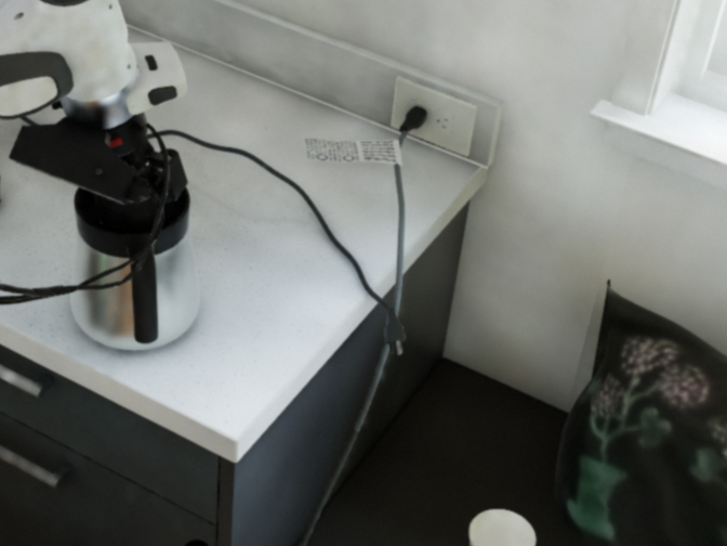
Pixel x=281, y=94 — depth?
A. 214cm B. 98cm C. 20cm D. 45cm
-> A
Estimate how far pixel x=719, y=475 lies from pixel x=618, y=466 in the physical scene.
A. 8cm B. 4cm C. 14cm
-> C
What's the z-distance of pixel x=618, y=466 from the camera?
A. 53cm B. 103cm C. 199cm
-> C
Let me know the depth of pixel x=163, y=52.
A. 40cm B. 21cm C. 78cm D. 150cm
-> D
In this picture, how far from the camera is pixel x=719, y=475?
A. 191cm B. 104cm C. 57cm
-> A
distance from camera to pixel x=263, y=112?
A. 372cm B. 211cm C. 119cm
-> B
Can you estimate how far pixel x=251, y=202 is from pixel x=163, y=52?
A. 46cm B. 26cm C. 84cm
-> A
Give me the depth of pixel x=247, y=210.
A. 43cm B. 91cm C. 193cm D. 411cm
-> C
